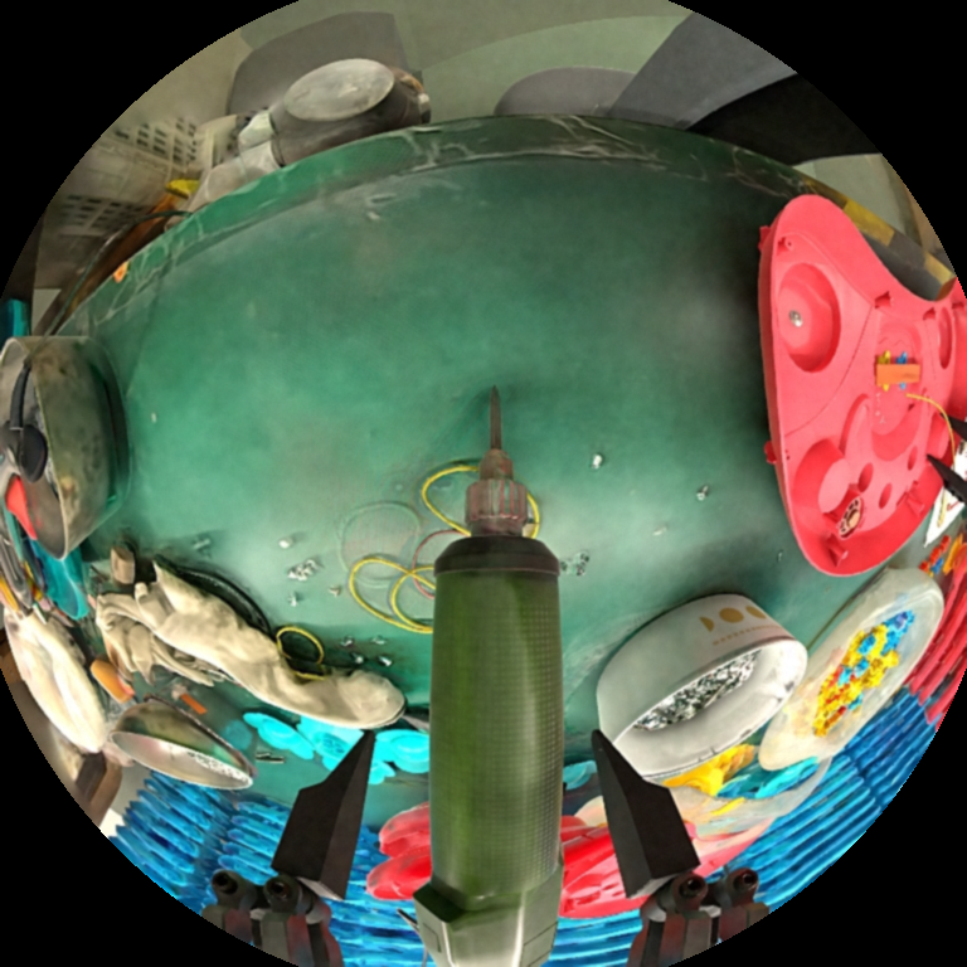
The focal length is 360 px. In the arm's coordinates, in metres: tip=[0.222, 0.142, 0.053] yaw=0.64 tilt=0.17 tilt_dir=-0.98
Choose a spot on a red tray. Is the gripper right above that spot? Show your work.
Red tray: at (844, 467)
Going straight down, the gripper lands at: (485, 697)
Error right in the image ~ 0.192 m
Error up in the image ~ 0.077 m
Image right, in the arm's axes = (cos(yaw), sin(yaw)) = (cos(0.64), sin(0.64)) = (0.802, 0.597)
Image up, in the arm's axes = (-sin(yaw), cos(yaw)) = (-0.597, 0.802)
Move = error right * image right + error up * image up = 0.192 * (0.802, 0.597) + 0.077 * (-0.597, 0.802) = (0.108, 0.176) m
Target = tip + move = (0.222, 0.142) + (0.108, 0.176) = (0.330, 0.318) m
Distance to move = sqrt(0.108**2 + 0.176**2) = 0.206 m
Lined up (within 0.02 m)? 0.206 >= 0.02, so no
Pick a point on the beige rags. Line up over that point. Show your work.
Beige rags: at (197, 644)
Going straight down, the gripper lands at: (485, 697)
Error right in the image ~ -0.191 m
Error up in the image ~ -0.045 m, ignoring height (the point only appears above the landing spot because of the viewpoint)
Image right, in the arm's axes = (cos(yaw), sin(yaw)) = (cos(0.64), sin(0.64)) = (0.802, 0.597)
Image up, in the arm's axes = (-sin(yaw), cos(yaw)) = (-0.597, 0.802)
Move = error right * image right + error up * image up = -0.191 * (0.802, 0.597) + (-0.045) * (-0.597, 0.802) = (-0.126, -0.150) m
Target = tip + move = (0.222, 0.142) + (-0.126, -0.150) = (0.096, -0.008) m
Distance to move = sqrt((-0.126)**2 + (-0.150)**2) = 0.196 m
Already lined up (within 0.02 m)? 0.196 >= 0.02, so no
